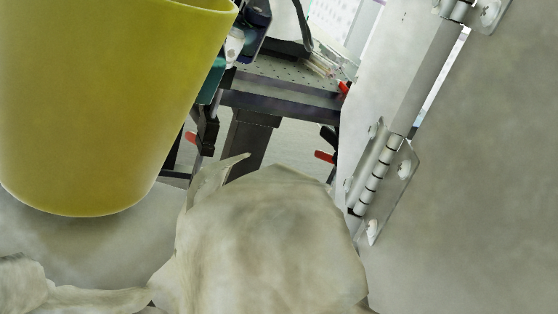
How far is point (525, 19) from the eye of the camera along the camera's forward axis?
0.383 feet

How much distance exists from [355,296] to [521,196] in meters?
0.05

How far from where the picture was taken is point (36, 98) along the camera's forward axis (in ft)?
0.35

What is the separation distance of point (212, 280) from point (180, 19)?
0.07 meters

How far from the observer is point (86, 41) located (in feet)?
0.32

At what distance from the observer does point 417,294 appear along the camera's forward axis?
0.417 ft

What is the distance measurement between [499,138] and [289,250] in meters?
0.07

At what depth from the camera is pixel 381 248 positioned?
0.540ft

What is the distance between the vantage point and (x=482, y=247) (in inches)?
4.10

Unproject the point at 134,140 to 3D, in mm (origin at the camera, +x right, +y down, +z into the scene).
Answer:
(-45, -5, 124)

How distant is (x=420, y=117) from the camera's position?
2.243 ft

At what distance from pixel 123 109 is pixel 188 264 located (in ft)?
0.16

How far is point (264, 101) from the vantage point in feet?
1.75

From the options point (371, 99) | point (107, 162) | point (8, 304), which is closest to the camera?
point (8, 304)

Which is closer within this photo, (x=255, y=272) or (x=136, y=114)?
(x=255, y=272)

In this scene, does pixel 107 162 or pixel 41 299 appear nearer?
pixel 41 299

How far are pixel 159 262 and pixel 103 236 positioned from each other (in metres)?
0.02

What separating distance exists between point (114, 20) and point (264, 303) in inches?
2.95

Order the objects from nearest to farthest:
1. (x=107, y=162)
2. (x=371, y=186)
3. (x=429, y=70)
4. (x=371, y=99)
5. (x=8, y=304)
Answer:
(x=8, y=304) < (x=107, y=162) < (x=429, y=70) < (x=371, y=186) < (x=371, y=99)

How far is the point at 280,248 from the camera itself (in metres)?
0.08

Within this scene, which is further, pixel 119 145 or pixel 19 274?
pixel 119 145

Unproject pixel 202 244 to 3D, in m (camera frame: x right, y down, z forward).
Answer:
(-0.019, 0.022, 0.097)

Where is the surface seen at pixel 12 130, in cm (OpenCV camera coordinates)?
(-7.8, -0.8, 11.5)
